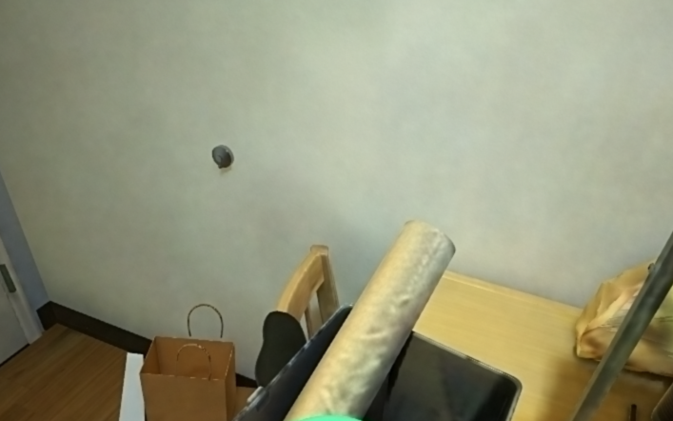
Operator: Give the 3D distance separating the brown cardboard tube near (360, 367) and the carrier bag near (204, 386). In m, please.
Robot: 0.926
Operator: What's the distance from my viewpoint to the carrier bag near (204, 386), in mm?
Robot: 1104
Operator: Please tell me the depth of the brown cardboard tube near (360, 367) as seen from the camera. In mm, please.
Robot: 300
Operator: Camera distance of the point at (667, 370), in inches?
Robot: 28.4
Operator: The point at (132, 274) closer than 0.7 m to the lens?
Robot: No
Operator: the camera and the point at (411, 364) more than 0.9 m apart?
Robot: No
